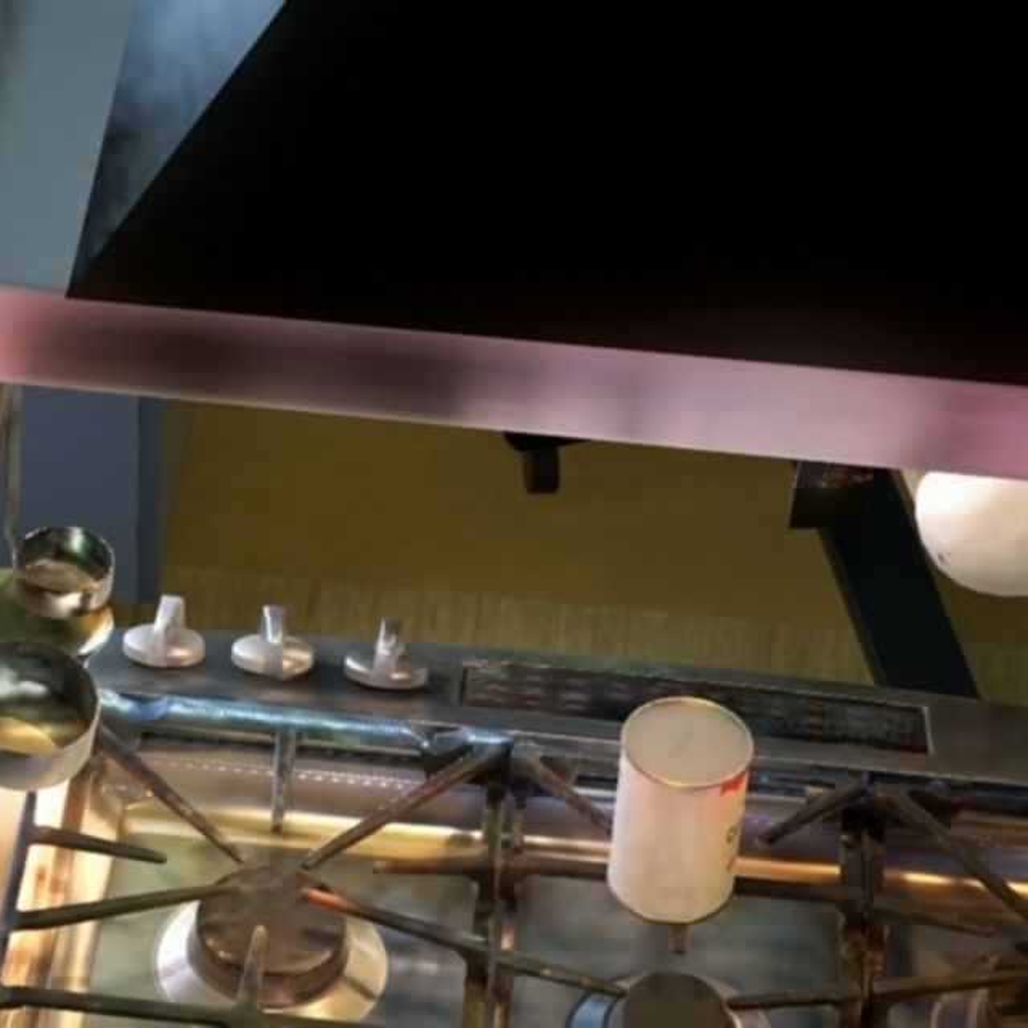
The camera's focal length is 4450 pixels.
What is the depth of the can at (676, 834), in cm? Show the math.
Real size ~ 13.3 cm
Opposite edges: (667, 925), (692, 698)
Size in the image = sqrt((692 - 667)**2 + (925 - 698)**2) = 228 px
Distance from the camera = focal length * real size / size in the image = 4450 * 13.3 / 228 = 259.6 cm
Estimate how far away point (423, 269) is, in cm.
174.1
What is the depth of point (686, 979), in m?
2.61
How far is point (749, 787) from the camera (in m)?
2.72
